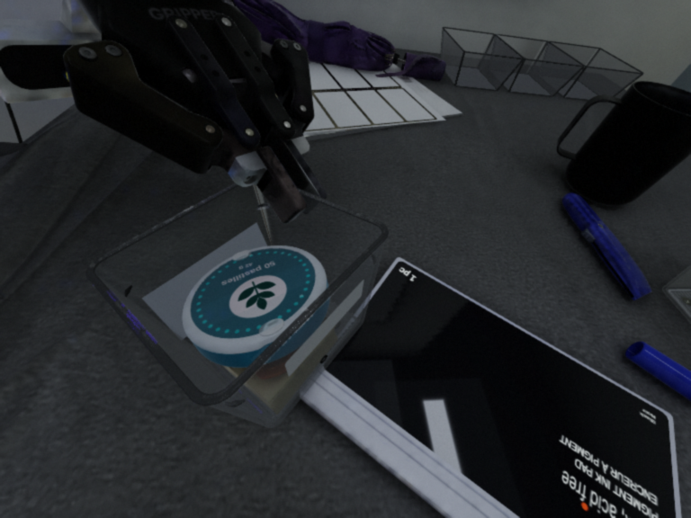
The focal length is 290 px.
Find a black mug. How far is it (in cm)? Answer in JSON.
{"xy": [641, 126], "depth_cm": 26.7}
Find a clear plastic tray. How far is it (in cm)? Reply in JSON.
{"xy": [572, 67], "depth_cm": 47.7}
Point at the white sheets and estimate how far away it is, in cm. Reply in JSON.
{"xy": [347, 101], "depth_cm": 40.6}
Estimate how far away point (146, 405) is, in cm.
16.1
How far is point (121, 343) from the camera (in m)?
0.179
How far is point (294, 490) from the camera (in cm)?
14.6
